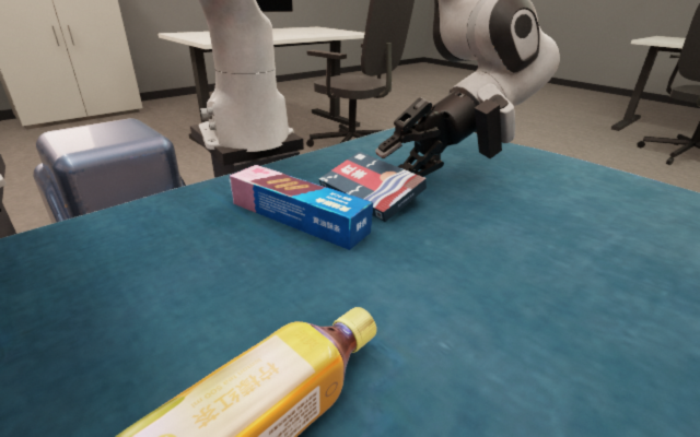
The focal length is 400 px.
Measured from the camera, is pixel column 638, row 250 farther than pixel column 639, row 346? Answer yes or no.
yes

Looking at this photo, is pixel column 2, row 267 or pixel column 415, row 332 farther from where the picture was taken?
pixel column 2, row 267

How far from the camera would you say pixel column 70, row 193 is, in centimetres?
70.1 cm

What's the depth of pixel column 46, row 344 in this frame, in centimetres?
36.4 cm

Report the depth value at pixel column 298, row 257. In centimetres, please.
49.3 cm

